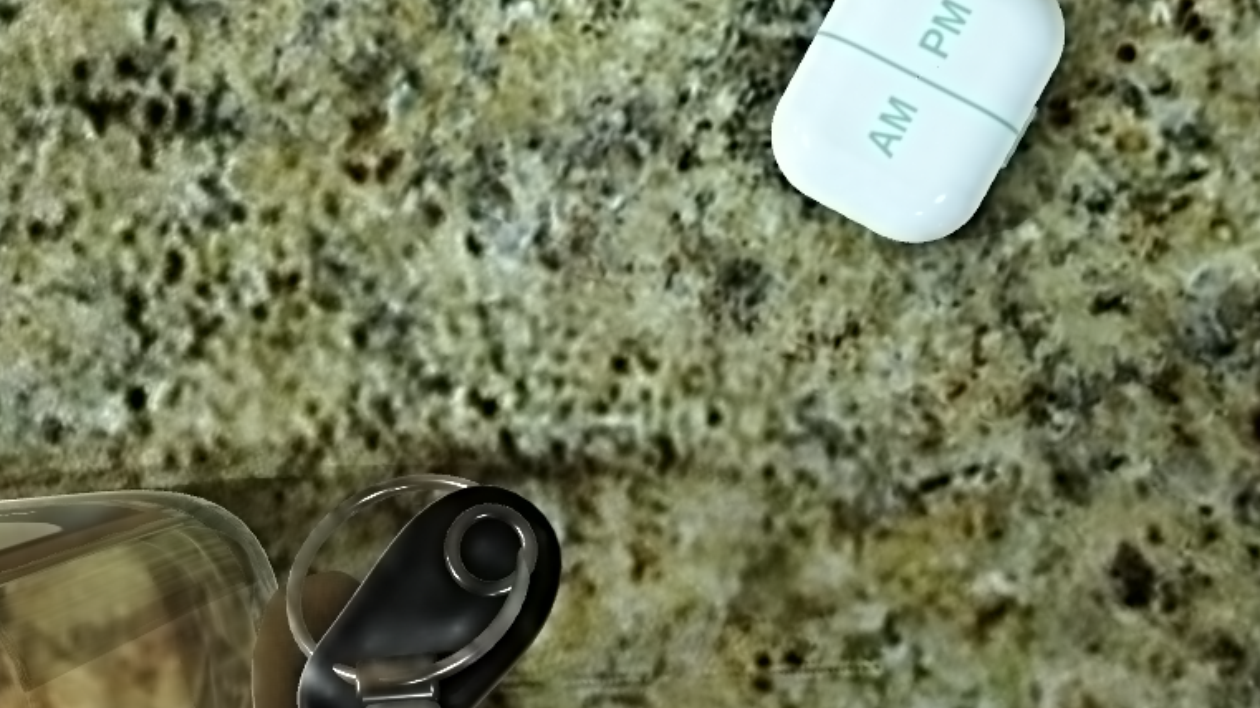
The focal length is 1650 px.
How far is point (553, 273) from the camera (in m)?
0.359
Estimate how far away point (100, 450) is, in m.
0.376
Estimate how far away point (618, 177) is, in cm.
35.8
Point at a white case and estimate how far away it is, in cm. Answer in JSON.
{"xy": [957, 65], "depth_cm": 32.3}
